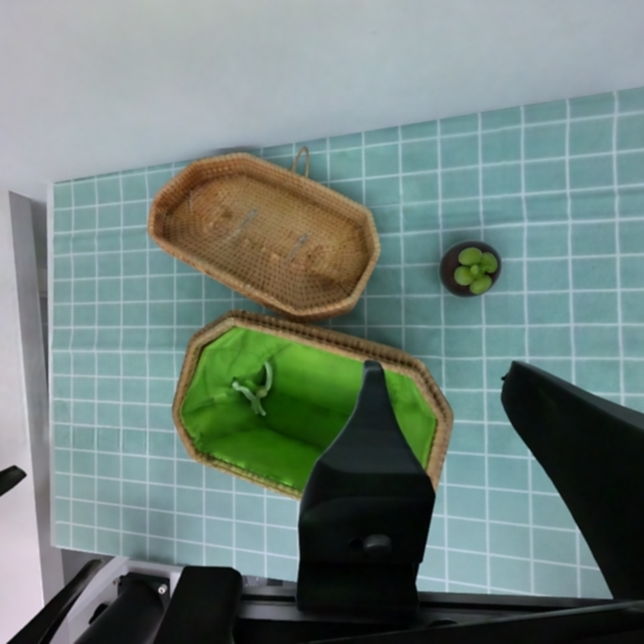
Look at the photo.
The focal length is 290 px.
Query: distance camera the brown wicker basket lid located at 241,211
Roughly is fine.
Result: 37 cm, roughly.
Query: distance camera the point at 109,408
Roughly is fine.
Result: 45 cm, roughly.
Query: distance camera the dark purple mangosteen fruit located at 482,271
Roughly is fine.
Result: 29 cm, roughly.
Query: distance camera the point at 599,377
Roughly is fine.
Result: 32 cm, roughly.
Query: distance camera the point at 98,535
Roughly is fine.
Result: 45 cm, roughly.
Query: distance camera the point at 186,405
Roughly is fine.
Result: 29 cm, roughly.
